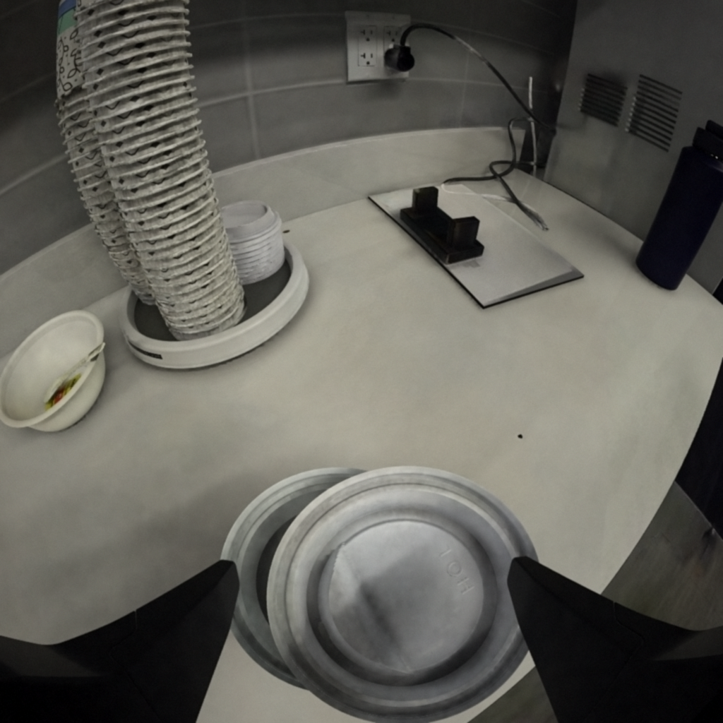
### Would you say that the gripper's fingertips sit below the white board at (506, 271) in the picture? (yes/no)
Yes

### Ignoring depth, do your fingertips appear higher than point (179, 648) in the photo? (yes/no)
Yes

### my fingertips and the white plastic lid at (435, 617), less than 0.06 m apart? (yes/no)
Yes

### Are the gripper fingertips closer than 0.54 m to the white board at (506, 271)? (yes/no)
Yes

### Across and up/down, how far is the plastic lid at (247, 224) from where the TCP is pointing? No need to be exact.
Left 0.12 m / up 0.17 m

